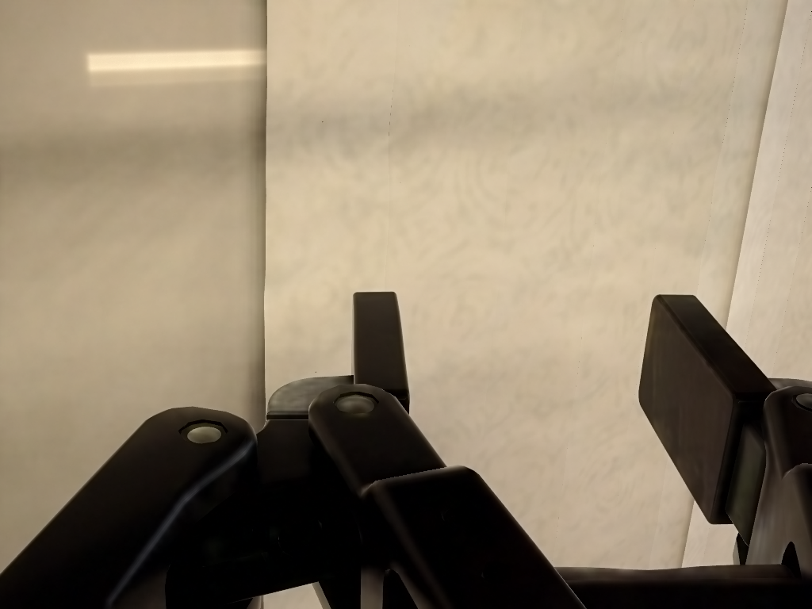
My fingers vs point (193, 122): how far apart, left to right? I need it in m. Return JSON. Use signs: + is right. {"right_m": -0.060}
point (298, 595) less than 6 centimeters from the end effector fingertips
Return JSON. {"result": false}
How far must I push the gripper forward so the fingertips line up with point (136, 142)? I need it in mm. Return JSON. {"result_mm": 48}
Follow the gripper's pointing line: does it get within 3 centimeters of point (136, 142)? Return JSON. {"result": false}
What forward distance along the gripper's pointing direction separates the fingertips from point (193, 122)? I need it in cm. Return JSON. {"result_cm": 5.5}
